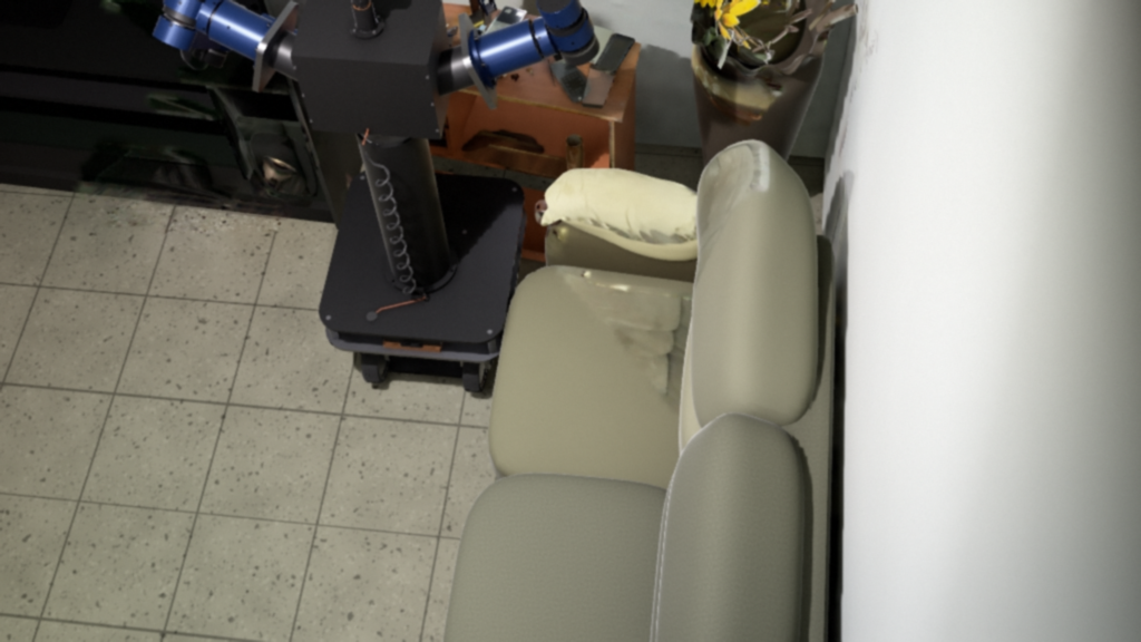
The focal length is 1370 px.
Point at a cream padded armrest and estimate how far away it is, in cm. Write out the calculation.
Pixel: (573, 197)
Opposite edges: (616, 245), (634, 171)
Size in the image = √((634 − 616)² + (245 − 171)²) = 76 px
True size ≈ 19.1 cm
Depth = focal length × true size / size in the image = 1370 × 19.1 / 76 = 344.3 cm
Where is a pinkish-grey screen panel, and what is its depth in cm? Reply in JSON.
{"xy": [592, 95], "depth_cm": 339.6}
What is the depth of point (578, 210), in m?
3.436
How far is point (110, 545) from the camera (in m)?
3.643
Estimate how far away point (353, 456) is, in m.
3.753
